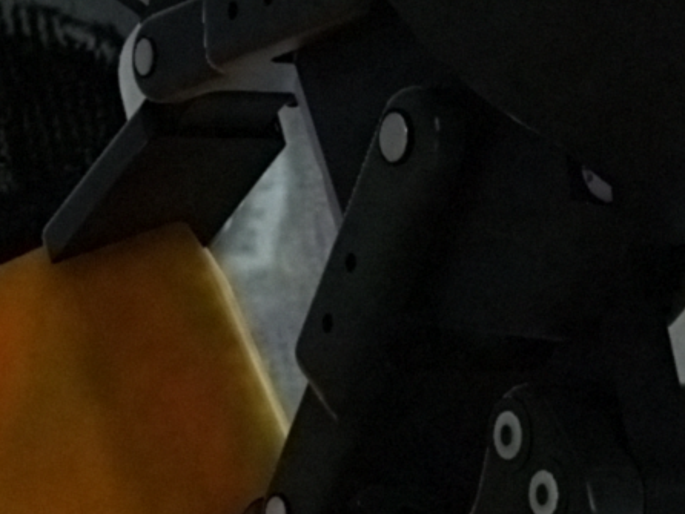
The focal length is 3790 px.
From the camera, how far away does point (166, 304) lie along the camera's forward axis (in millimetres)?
529

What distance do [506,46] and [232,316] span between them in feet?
0.443

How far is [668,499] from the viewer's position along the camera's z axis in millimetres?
428

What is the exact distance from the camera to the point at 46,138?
73.7 cm

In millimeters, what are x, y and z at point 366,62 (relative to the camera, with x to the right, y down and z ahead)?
(3, -24, 466)

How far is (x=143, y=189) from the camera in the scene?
1.722 feet

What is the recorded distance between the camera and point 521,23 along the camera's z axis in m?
0.407

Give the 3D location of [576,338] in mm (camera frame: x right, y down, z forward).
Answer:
(27, 9, 438)

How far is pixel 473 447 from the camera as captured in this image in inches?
18.73

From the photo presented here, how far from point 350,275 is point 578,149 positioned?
1.89 inches

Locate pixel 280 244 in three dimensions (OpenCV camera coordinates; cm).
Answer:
(-1.1, -0.2, 69.9)

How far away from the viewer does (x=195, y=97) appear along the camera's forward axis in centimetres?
51.0

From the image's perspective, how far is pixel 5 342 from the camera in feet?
1.751

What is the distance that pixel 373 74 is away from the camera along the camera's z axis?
464 mm
